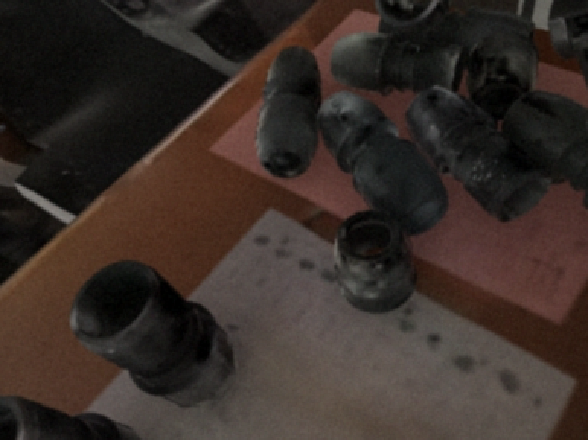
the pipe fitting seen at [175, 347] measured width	1.4in
